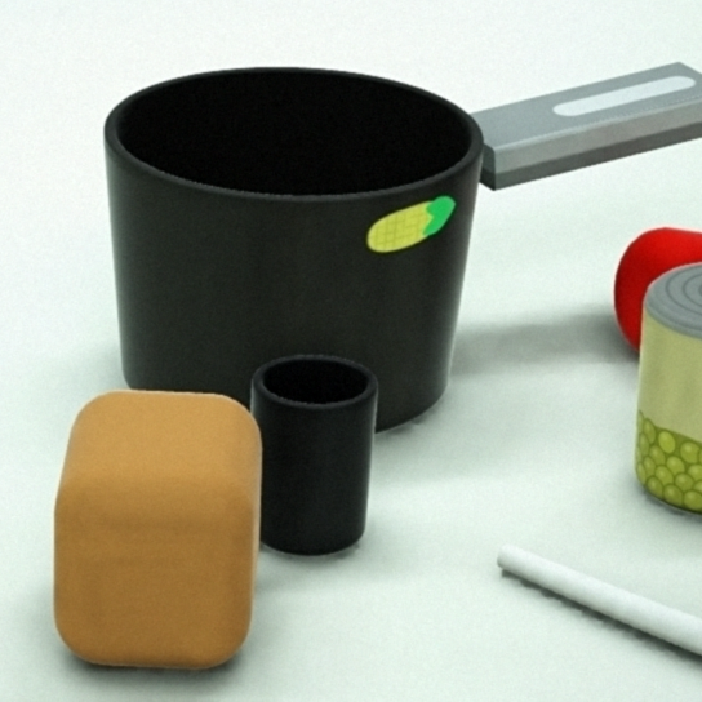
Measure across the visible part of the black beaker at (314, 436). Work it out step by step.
Real span ≈ 4.8 cm
Opposite edges: (314, 355), (314, 556)
Span in pixels = 556 - 355 = 201 px
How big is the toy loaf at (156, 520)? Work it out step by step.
Real span ≈ 6.5 cm
Opposite edges: (150, 667), (163, 391)
Span in pixels = √((163 - 150)² + (667 - 391)²) = 276 px
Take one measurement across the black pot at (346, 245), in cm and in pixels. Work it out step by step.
Real span ≈ 8.8 cm
Opposite edges: (417, 86), (421, 415)
Span in pixels = √((421 - 417)² + (415 - 86)²) = 329 px
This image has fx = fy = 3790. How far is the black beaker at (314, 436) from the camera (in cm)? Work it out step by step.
Depth = focal length × real span / span in pixels = 3790 × 4.8 / 201 = 90.5 cm
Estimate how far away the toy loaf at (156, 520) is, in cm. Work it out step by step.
Depth = focal length × real span / span in pixels = 3790 × 6.5 / 276 = 89.3 cm
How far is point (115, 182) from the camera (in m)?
0.944
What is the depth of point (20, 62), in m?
1.195
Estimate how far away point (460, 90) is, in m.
1.180
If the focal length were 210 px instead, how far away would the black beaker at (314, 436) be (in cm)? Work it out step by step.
Depth = focal length × real span / span in pixels = 210 × 4.8 / 201 = 5.0 cm
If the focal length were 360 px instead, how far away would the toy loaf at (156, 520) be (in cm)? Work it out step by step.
Depth = focal length × real span / span in pixels = 360 × 6.5 / 276 = 8.5 cm
